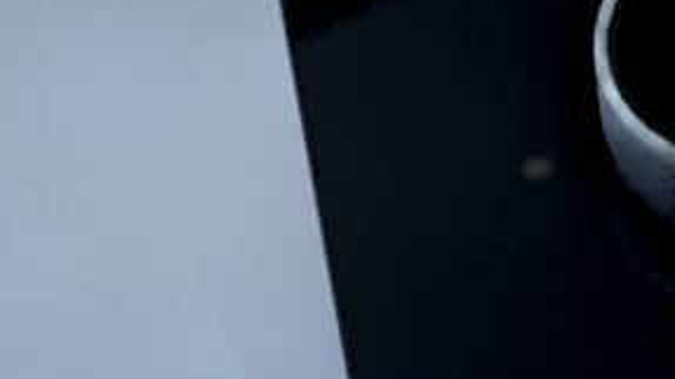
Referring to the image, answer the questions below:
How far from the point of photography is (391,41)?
1.116ft

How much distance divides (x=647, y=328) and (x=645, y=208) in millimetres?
19

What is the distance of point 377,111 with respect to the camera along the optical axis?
337 mm

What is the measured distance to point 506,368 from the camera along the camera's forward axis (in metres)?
0.321

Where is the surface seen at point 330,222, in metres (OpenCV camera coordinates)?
(-0.001, 0.005, 0.332)

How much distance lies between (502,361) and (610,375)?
0.63 inches

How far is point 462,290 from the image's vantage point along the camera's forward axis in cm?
32.6

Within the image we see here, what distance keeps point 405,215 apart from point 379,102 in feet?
0.063

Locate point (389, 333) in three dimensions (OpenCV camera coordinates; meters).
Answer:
(0.008, 0.022, 0.325)

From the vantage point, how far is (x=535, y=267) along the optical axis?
1.067ft

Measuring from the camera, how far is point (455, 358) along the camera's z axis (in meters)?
0.323

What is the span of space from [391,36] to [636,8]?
5.3cm

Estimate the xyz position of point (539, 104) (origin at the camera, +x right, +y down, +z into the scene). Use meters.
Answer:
(0.031, -0.013, 0.333)

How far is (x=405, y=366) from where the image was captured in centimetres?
32.3

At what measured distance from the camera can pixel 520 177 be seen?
1.082ft

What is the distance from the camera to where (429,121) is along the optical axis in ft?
1.099
